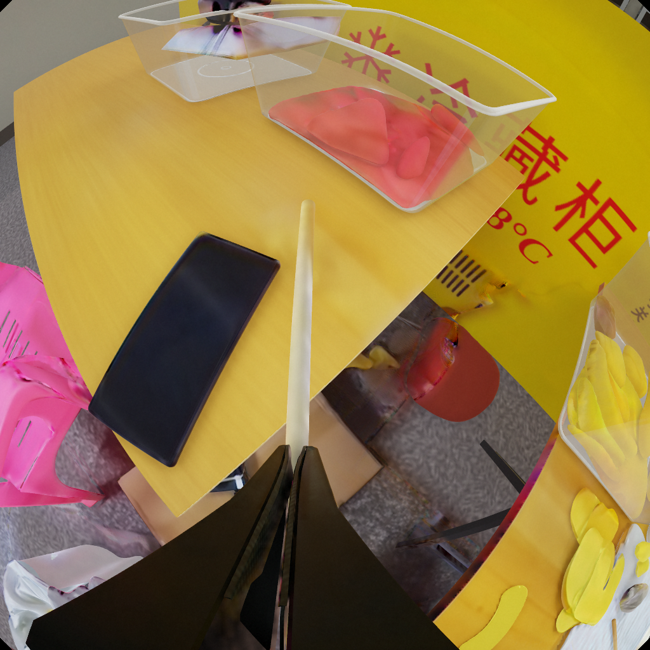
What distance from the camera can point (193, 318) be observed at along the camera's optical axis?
0.651ft

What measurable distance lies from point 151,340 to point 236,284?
0.236 ft

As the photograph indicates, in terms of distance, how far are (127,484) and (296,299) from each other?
561 millimetres

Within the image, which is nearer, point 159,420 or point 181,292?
point 159,420

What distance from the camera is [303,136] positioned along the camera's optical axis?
300 mm

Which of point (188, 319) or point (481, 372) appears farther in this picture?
point (481, 372)

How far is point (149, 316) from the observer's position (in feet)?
0.636

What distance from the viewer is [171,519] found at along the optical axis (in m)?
0.428

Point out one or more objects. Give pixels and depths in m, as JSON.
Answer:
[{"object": "black phone", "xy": [232, 280], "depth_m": 0.214}, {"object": "clear bin", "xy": [365, 101], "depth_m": 0.203}, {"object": "stick", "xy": [304, 258], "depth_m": 0.129}]

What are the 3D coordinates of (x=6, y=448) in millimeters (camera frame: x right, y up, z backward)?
(-337, -131, -184)

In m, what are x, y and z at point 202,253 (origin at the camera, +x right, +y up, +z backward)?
(-0.093, 0.054, -0.220)

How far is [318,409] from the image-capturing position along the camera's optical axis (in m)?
0.554

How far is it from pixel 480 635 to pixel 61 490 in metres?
0.688

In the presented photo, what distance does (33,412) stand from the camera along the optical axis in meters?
0.277

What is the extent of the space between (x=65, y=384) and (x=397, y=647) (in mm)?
464

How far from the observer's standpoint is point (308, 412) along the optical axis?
9.8cm

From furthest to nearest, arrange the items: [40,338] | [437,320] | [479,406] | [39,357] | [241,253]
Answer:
[437,320] → [479,406] → [40,338] → [39,357] → [241,253]

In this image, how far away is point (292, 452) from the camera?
8.9 centimetres
